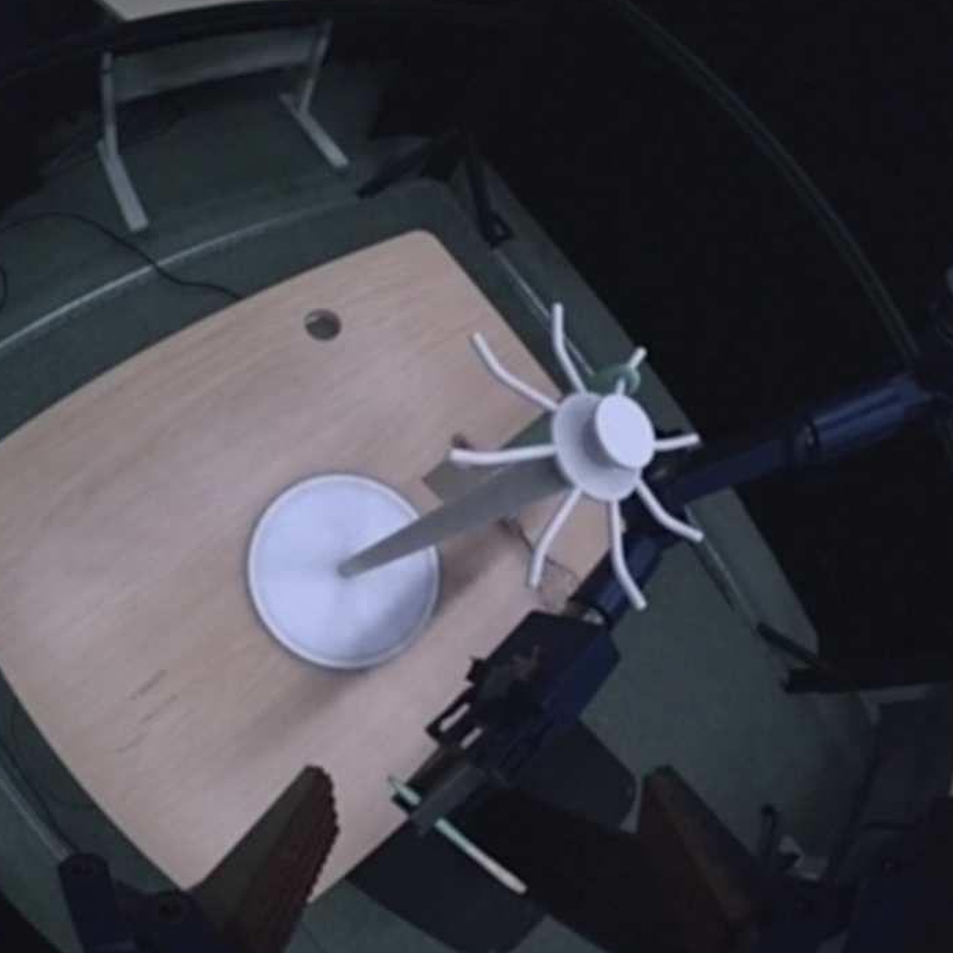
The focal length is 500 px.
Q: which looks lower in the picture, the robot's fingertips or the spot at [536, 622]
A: the robot's fingertips
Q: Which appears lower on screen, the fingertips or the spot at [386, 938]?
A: the spot at [386, 938]
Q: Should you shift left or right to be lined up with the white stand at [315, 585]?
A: left
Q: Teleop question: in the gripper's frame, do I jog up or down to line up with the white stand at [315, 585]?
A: down
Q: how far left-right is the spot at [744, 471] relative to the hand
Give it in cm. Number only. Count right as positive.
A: 23.6
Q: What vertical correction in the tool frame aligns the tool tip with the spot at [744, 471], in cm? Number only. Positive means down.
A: -9.4
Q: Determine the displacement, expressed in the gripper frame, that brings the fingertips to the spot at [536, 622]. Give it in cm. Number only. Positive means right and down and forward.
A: 3.9, 2.8, 28.3
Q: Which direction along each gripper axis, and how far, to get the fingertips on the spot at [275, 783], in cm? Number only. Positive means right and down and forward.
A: -21.5, 22.7, 30.6
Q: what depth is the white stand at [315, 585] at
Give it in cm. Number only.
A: 48.1
